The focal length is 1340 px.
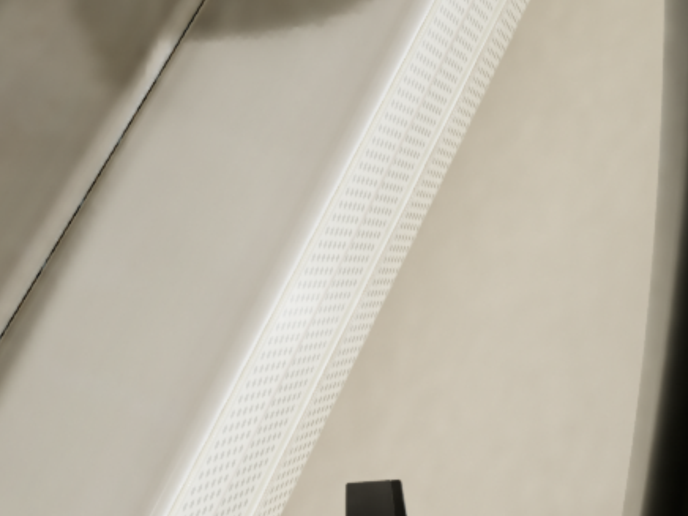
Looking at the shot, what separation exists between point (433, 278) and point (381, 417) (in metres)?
0.06

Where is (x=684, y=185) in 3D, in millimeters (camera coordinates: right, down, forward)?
(44, -9, 174)

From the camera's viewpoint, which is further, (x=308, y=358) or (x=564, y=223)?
(x=564, y=223)

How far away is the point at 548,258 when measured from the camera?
538mm

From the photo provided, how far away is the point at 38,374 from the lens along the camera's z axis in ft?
1.27

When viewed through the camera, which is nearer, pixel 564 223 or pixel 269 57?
pixel 269 57

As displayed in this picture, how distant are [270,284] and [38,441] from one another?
0.08 m

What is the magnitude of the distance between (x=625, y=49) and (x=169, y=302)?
273mm

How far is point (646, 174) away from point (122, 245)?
9.48 inches

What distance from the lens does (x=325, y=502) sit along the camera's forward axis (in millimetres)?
499

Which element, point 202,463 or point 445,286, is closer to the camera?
point 202,463

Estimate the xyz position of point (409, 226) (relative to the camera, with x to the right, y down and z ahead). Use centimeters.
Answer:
(2.5, -1.2, 52.2)

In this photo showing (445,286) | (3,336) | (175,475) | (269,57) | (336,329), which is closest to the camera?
(175,475)

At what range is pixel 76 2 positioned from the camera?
0.45m

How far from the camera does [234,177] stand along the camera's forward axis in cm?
41.5

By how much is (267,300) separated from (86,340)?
54 millimetres

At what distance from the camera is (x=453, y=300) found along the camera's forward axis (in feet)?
1.75

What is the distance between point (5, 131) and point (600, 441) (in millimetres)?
241

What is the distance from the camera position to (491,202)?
1.814 ft

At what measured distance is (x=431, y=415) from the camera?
0.51 m

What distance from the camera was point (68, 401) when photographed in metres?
0.38

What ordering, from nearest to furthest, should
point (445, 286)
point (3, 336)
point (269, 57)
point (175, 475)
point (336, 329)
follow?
point (175, 475) → point (3, 336) → point (269, 57) → point (336, 329) → point (445, 286)

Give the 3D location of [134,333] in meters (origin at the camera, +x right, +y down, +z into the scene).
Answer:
(-0.061, 0.022, 0.392)
